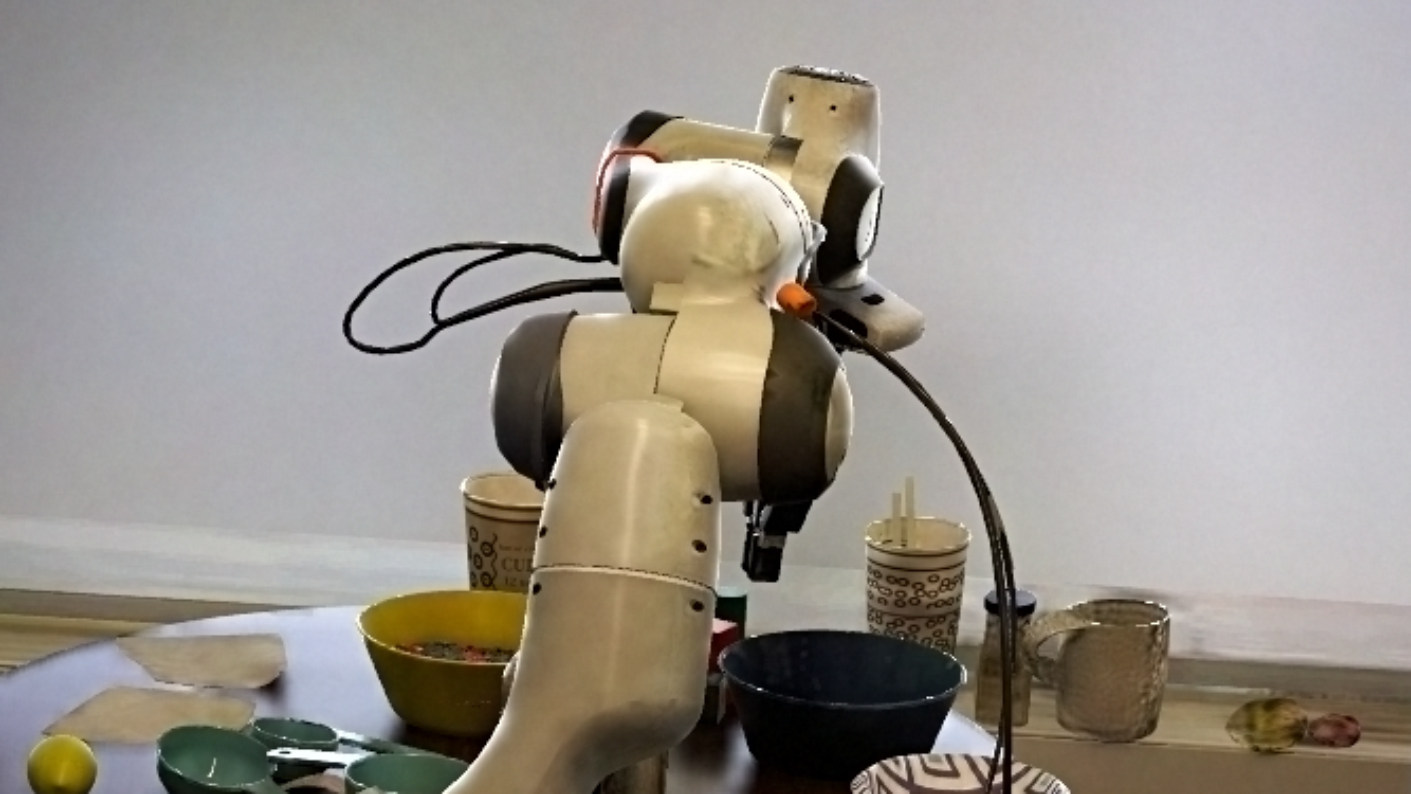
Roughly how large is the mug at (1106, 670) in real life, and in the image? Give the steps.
Physical size ≈ 11.3 cm
Opposite edges: (1028, 670), (1167, 670)
Size in the image = 1167 − 1028 = 139 px
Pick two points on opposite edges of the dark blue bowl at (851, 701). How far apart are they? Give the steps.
Physical size ≈ 15.1 cm
Opposite edges: (734, 705), (951, 705)
Size in the image = 951 − 734 = 217 px
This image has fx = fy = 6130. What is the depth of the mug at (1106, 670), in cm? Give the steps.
Depth = focal length × physical size ÷ size in the image = 6130 × 11.3 ÷ 139 = 498.3 cm
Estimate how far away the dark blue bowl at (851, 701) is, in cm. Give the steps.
Depth = focal length × physical size ÷ size in the image = 6130 × 15.1 ÷ 217 = 426.6 cm
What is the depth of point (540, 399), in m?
3.65
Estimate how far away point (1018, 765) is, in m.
4.21
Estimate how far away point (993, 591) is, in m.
5.01
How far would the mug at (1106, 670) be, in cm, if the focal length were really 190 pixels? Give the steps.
Depth = focal length × physical size ÷ size in the image = 190 × 11.3 ÷ 139 = 15.4 cm
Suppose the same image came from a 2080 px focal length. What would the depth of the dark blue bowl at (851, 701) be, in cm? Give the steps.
Depth = focal length × physical size ÷ size in the image = 2080 × 15.1 ÷ 217 = 144.7 cm
